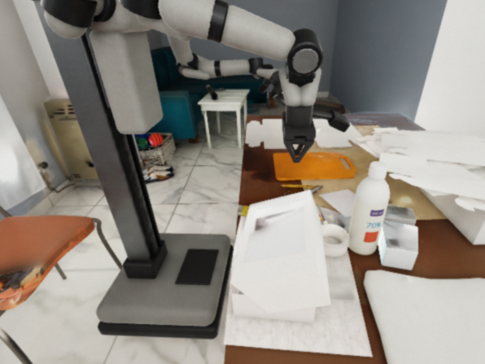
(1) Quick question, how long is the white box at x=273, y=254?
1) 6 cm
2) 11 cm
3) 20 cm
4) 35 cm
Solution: 3
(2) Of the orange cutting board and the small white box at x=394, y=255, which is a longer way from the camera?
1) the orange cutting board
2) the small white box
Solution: 1
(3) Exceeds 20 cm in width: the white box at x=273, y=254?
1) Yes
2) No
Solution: 2
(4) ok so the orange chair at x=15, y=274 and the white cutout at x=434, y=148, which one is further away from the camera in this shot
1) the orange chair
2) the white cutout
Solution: 1
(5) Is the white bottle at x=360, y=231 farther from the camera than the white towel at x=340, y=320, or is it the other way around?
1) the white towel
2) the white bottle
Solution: 2
